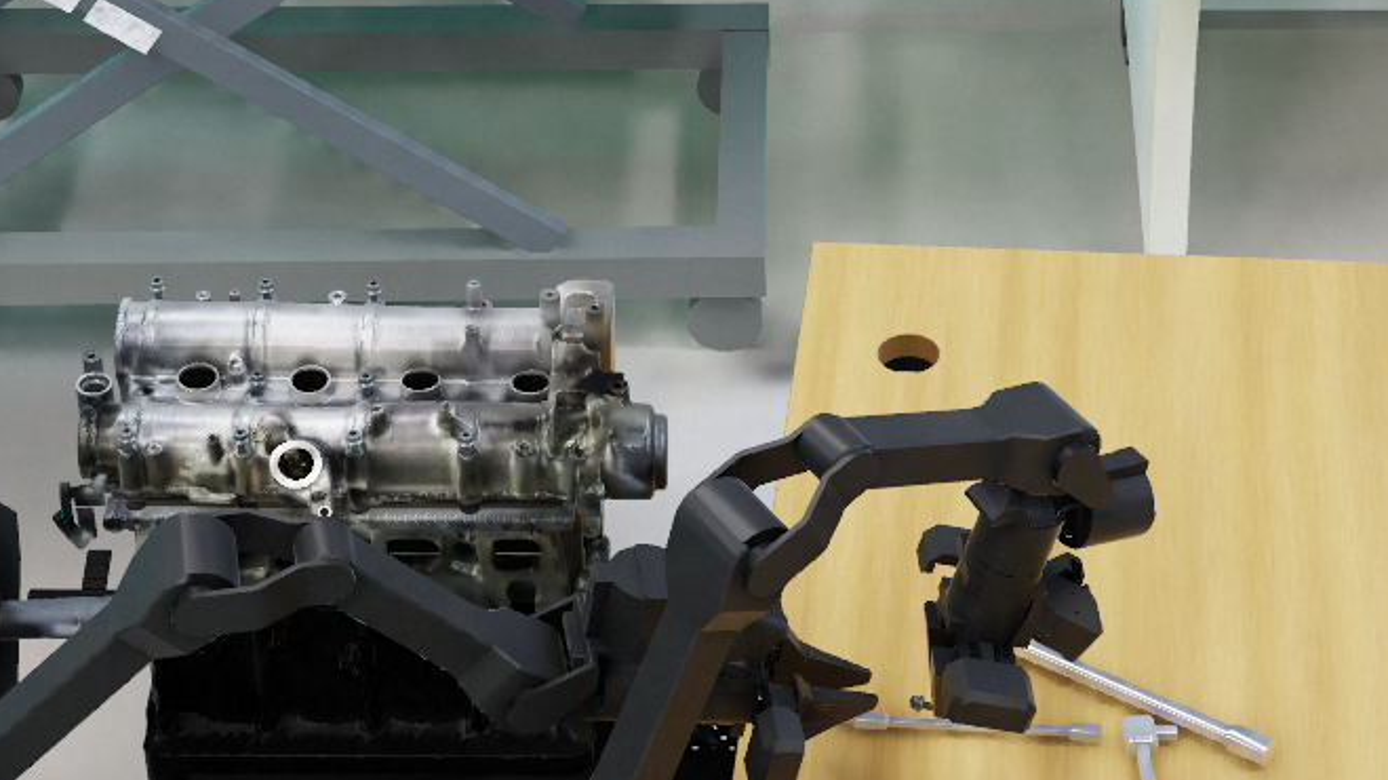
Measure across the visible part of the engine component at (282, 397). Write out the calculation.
Real span ~ 40.5 cm
Edge pixels: (76, 397), (629, 397)
Span in the image = 629 - 76 = 553 px
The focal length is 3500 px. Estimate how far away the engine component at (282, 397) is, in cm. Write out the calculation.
Distance = focal length * real span / span in the image = 3500 * 40.5 / 553 = 256.3 cm
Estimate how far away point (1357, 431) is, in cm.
289.1
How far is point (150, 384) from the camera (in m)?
2.625
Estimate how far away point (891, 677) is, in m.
2.653
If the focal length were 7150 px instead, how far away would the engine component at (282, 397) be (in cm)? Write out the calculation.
Distance = focal length * real span / span in the image = 7150 * 40.5 / 553 = 523.6 cm
